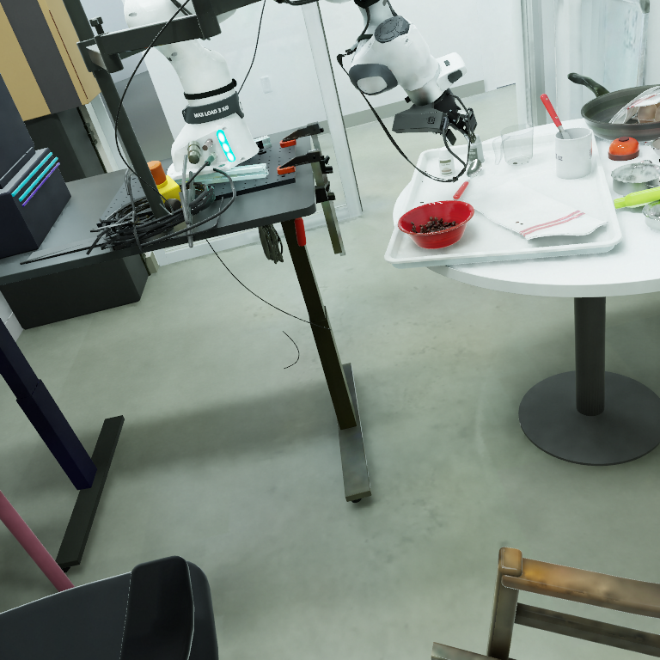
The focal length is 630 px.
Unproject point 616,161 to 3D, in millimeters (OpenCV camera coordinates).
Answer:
(683, -400, 1505)

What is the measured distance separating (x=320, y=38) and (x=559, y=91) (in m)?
1.167

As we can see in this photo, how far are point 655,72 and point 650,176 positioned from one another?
3.559ft

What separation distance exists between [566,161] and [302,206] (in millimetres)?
647

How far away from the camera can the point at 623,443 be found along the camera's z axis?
170.4 centimetres

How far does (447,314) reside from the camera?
243.8 centimetres

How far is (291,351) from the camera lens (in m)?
2.470

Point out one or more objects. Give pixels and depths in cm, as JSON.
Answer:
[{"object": "clear cup", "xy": [522, 139], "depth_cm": 156.2}, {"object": "orange kitchen timer", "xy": [623, 149], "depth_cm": 148.8}, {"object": "white towel", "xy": [520, 205], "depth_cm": 140.3}, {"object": "red bowl", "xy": [438, 239], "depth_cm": 129.9}, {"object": "white mug", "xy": [570, 166], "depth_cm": 145.4}, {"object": "wooden chair", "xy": [644, 595], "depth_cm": 77.2}]

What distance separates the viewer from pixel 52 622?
1.118 m

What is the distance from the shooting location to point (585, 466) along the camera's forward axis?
5.555ft

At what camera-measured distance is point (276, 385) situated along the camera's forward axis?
2.311 metres

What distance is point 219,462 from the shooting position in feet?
6.670

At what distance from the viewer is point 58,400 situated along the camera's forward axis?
2558 mm

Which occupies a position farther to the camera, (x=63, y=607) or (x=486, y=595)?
(x=486, y=595)

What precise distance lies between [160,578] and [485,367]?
1451mm

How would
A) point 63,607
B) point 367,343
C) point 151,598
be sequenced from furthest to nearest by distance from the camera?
1. point 367,343
2. point 63,607
3. point 151,598

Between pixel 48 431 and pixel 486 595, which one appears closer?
pixel 486 595

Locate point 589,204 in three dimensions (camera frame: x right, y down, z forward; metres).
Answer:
(0.555, -0.269, 1.350)
